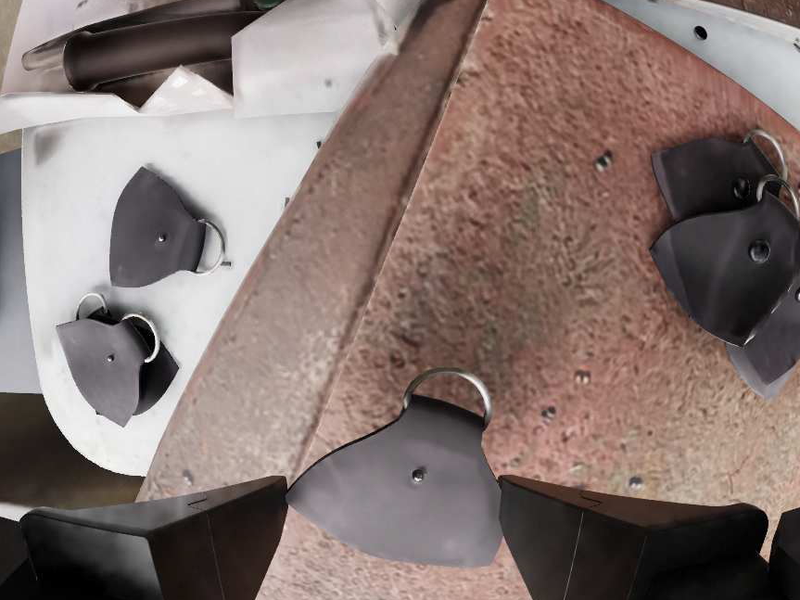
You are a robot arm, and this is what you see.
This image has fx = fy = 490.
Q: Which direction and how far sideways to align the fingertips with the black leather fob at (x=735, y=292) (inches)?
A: right by 4.6 in
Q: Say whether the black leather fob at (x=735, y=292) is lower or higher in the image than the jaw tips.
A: higher
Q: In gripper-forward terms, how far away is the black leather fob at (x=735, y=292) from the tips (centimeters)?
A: 1.5 cm
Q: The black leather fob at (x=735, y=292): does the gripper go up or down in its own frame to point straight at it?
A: up
